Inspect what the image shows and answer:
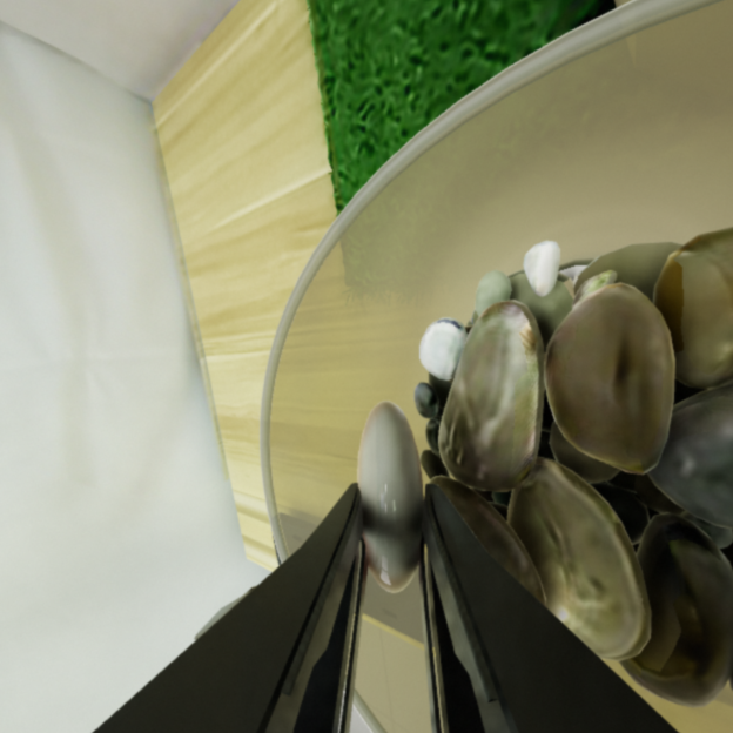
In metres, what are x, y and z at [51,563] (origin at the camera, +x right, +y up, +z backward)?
(-0.285, -0.183, -0.301)

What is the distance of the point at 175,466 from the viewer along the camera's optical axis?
1.263 ft

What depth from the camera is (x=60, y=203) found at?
1.049 ft

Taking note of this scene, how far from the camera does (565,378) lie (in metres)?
0.081

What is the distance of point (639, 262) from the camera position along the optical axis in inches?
3.61

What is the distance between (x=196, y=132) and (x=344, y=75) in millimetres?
206

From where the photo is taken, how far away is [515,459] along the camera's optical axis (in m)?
0.102

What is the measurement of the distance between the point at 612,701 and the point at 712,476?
7.1cm

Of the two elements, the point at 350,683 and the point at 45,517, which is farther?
the point at 45,517

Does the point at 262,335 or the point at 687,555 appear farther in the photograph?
the point at 262,335

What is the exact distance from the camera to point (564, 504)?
3.66 inches

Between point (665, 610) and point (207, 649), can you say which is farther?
point (665, 610)

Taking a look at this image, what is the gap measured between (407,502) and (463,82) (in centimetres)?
23.0

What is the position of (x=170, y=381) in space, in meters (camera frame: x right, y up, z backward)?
(-0.228, -0.019, -0.384)

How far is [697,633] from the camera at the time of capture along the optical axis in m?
0.070

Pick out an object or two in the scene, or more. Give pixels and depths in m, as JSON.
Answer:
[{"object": "grey brown pebble", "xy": [505, 340], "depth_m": 0.094}, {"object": "smooth pebble", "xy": [402, 518], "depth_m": 0.073}, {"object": "white pebble", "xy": [539, 271], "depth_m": 0.099}]

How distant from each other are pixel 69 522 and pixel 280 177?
380 millimetres

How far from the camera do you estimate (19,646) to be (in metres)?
0.284
